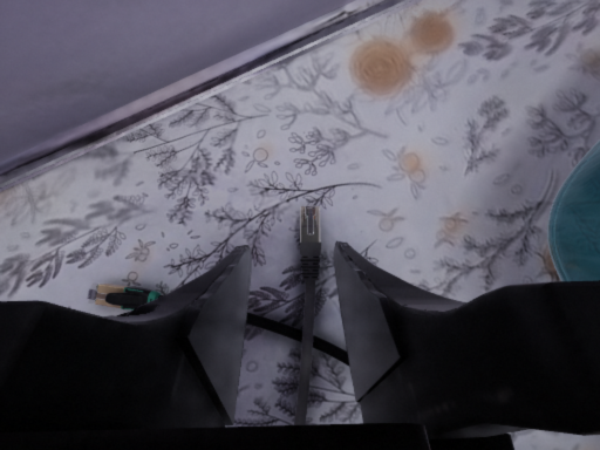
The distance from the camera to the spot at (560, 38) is 19.9 centimetres.
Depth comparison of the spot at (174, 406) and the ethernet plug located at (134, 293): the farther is the ethernet plug located at (134, 293).
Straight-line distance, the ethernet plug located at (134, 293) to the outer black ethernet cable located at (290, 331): 9.2 centimetres.
